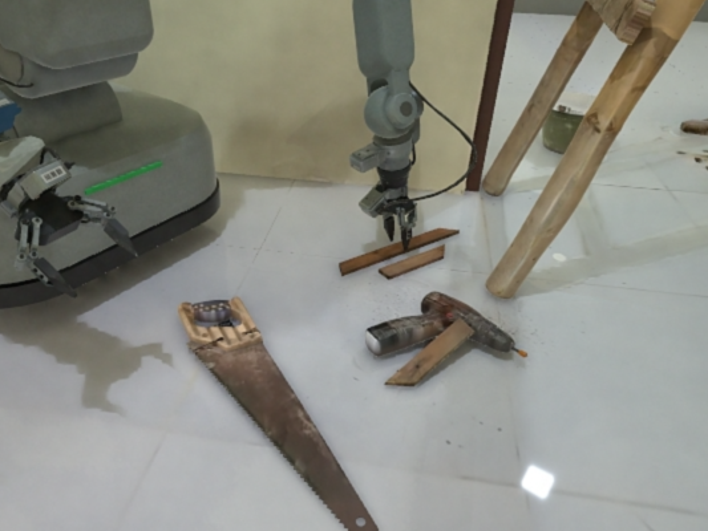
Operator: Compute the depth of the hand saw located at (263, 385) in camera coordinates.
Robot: Measured from the camera, the hand saw located at (263, 385) is 853mm away.
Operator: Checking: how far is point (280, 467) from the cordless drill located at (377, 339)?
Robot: Point (280, 467) and the cordless drill located at (377, 339) are 263mm apart.
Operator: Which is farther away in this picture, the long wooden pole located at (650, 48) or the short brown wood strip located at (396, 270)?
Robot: Given the long wooden pole located at (650, 48) and the short brown wood strip located at (396, 270), the farther one from the lens is the short brown wood strip.
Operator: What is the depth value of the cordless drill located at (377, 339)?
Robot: The z-distance from the camera to the cordless drill located at (377, 339) is 907mm.
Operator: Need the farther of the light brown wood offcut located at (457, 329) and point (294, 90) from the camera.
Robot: Of the pair the light brown wood offcut located at (457, 329) and point (294, 90), the one farther out is point (294, 90).
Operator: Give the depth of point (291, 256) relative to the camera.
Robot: In this image, the depth of point (291, 256) is roughly 1179mm.
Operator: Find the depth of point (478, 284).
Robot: Along the camera's viewing axis, point (478, 284) is 1123mm out.
